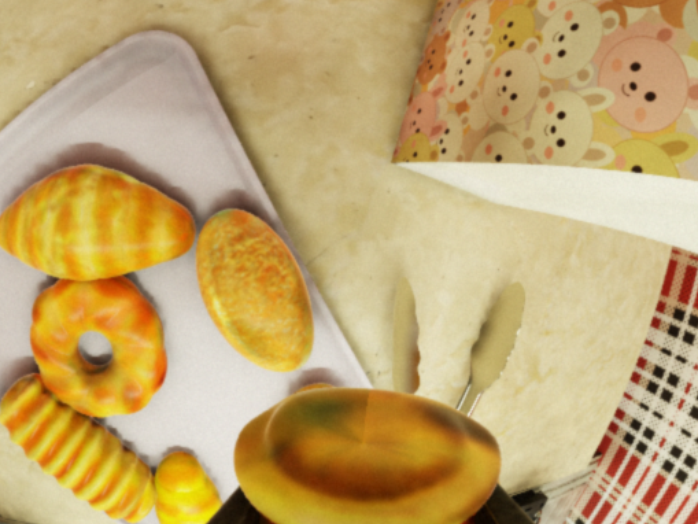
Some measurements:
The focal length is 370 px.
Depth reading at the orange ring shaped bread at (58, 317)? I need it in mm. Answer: 185 mm
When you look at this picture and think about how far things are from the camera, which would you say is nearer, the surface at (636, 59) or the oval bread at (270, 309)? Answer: the surface at (636, 59)
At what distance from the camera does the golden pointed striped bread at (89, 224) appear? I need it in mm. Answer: 169 mm
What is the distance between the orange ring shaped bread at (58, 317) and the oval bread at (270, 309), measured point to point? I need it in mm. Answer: 143 mm
